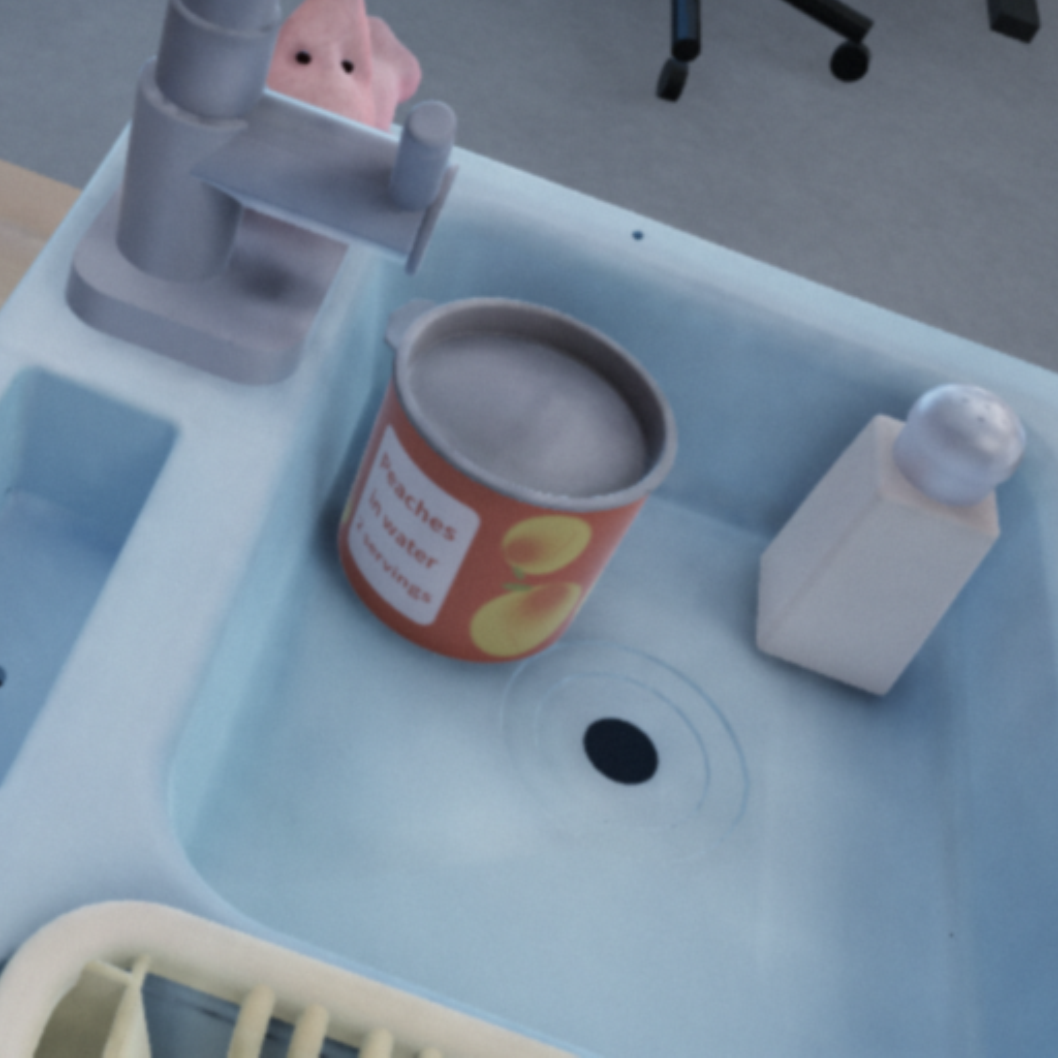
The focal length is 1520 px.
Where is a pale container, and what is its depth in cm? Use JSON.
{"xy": [883, 575], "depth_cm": 35.2}
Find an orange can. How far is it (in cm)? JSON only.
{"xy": [482, 550], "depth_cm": 32.4}
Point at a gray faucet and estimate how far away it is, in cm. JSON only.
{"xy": [201, 277], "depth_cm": 32.0}
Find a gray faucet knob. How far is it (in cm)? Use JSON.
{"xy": [424, 139], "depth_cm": 26.3}
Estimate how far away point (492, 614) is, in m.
0.338
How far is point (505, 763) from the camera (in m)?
0.336
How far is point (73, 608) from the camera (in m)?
0.313
